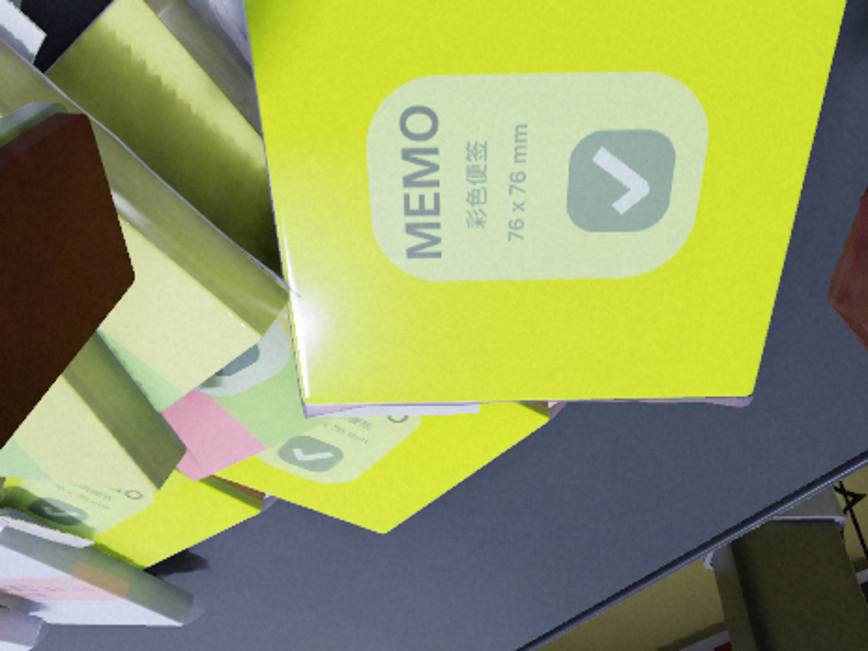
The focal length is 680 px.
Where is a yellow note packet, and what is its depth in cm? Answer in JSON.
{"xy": [419, 30], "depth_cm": 8.7}
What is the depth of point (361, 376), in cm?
11.3
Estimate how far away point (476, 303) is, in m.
0.106
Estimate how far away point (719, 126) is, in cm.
9.4
